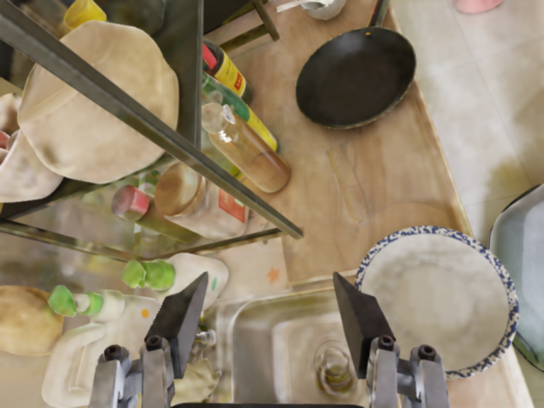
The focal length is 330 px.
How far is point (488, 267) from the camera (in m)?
0.410
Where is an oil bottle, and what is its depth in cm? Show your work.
Position in the image: (248, 146)
Opposite edges: (229, 160), (256, 133)
Apparent span = √((256 − 229)² + (160 − 133)²) = 38 px
True span ≈ 6.1 cm
Distance = focal length × true span ÷ apparent span = 330 × 6.1 ÷ 38 = 53.0 cm
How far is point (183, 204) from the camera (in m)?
0.521
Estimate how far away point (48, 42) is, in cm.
20.4
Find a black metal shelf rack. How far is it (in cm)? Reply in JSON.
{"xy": [43, 50], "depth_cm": 20.2}
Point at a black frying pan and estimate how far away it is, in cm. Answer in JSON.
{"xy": [359, 83], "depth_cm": 63.6}
